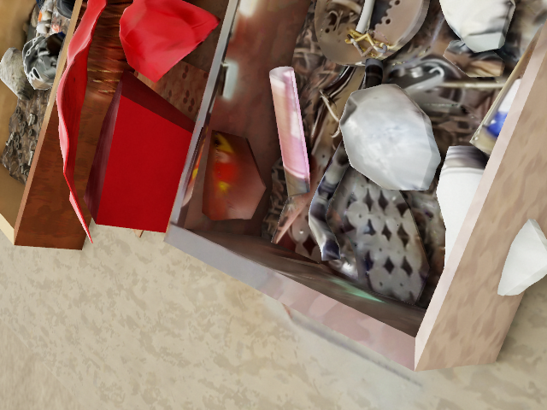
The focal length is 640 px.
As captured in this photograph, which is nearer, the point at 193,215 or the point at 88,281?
the point at 193,215

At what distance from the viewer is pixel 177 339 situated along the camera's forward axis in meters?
0.75

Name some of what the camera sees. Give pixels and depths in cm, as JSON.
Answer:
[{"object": "flat reddish-brown slab", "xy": [241, 178], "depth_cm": 57.7}, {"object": "pink marker", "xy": [285, 123], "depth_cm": 58.4}]

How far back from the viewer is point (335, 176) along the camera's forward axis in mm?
540

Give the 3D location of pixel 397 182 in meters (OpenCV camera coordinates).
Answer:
(0.094, -0.017, 0.484)

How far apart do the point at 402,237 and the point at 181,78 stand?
41.3 cm

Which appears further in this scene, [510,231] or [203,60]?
[203,60]

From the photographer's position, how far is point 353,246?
534 millimetres

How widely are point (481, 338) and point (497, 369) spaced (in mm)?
44

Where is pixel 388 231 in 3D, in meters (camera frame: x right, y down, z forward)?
(0.092, 0.021, 0.512)

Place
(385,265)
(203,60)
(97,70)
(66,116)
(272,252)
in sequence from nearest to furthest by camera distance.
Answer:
(385,265) < (272,252) < (66,116) < (203,60) < (97,70)

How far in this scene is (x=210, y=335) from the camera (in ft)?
2.33

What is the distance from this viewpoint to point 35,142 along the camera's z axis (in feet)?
3.42

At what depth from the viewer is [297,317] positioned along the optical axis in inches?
24.37

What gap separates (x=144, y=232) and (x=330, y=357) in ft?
1.12

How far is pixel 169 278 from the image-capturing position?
77.6cm

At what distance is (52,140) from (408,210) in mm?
534

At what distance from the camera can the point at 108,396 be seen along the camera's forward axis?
33.23 inches
